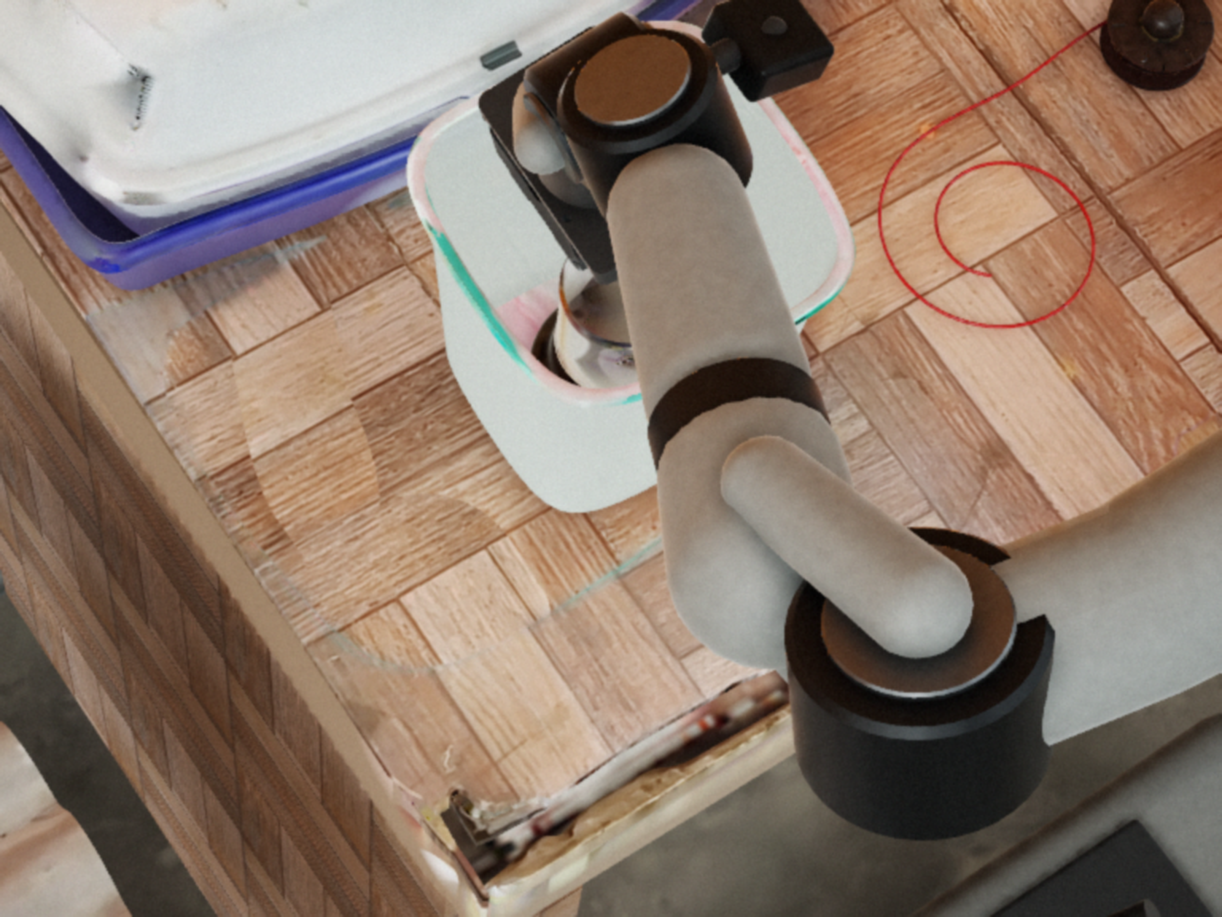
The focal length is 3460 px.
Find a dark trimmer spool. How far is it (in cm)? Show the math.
Pixel: (1173, 29)
Endpoints: (1099, 46), (1210, 46)
Span in the image = 1210 - 1099 = 111 px
Real span ≈ 5.8 cm
Depth = focal length · real span / span in the image = 3460 · 5.8 / 111 = 180.8 cm
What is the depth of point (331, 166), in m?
1.696
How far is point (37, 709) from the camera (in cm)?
259.0
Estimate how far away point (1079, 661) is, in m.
1.125
